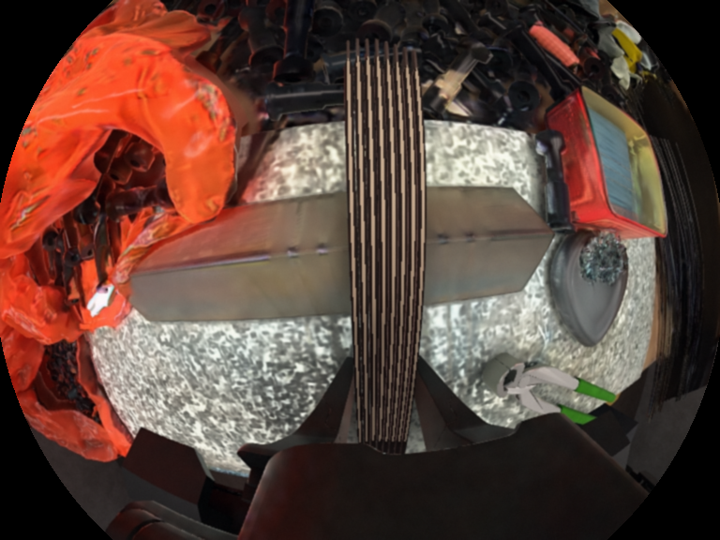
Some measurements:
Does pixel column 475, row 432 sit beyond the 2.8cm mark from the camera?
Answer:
yes
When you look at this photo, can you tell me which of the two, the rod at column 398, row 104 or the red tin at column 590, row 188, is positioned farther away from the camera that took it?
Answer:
red tin
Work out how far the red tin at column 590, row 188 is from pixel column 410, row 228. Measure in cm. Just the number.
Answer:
13.4
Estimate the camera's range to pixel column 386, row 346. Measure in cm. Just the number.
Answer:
11.5
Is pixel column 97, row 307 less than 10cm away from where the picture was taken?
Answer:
no
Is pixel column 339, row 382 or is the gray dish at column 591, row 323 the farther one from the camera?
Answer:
gray dish at column 591, row 323
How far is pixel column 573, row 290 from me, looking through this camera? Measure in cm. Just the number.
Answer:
13.0
